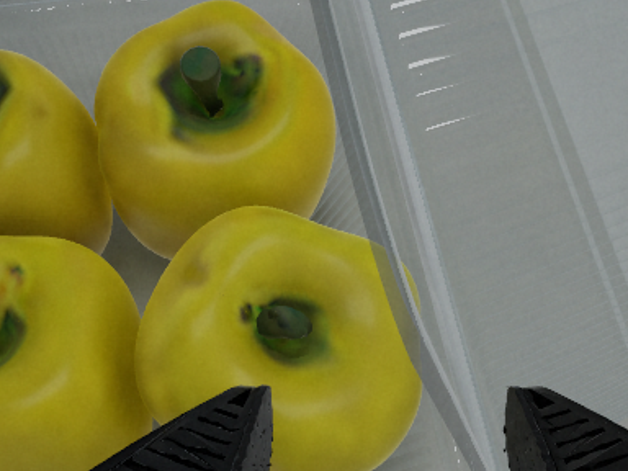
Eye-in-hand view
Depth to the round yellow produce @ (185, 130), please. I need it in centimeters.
26.9 centimeters
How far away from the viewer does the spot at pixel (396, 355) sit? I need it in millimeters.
230 millimeters
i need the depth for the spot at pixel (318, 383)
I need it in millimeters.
222 millimeters
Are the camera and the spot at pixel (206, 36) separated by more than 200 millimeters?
Yes
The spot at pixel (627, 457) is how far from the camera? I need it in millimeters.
107 millimeters
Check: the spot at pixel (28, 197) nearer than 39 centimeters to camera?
Yes
